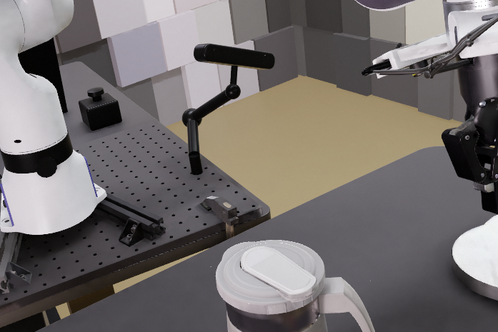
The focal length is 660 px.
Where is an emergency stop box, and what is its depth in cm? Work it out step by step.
Pixel: (93, 118)
Endpoints: (93, 87), (105, 126)
Apparent size = sqrt((105 - 93)^2 + (126 - 87)^2) = 41 px
True size ≈ 9.6 cm
Depth = focal length * true size / apparent size = 660 * 9.6 / 41 = 154.5 cm
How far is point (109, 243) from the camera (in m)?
1.061
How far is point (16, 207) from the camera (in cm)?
106.2
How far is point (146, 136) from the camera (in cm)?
142.6
